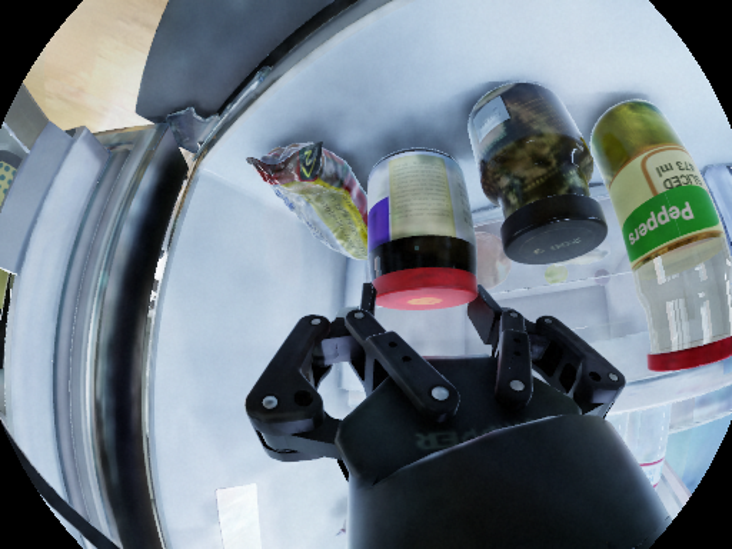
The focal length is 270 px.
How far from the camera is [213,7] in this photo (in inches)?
3.54

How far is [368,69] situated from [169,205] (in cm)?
20.5

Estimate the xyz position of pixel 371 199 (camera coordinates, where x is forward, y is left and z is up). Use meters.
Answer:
(0.165, -0.003, 0.047)

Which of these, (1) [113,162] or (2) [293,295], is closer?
(1) [113,162]

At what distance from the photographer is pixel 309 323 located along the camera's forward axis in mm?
112

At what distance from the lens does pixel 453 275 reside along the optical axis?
5.14 inches

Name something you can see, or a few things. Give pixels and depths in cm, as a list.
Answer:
- red-lidded jar (671, 300): 7.1 cm
- black-lidded jar (511, 119): 10.6 cm
- snack pack (335, 203): 19.8 cm

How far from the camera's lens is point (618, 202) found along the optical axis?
0.11 meters

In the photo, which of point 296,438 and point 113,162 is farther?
point 113,162

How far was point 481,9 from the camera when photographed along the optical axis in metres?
0.07

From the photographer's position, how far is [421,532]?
0.091 feet

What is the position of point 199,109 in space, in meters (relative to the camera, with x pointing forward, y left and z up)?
(0.172, 0.143, 0.142)

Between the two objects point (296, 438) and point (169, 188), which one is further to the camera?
point (169, 188)

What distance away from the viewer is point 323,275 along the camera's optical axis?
29.5cm

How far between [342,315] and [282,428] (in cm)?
6.9

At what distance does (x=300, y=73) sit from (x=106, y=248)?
0.562ft

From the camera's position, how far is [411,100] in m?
0.14

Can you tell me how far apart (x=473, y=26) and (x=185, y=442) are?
0.32 meters
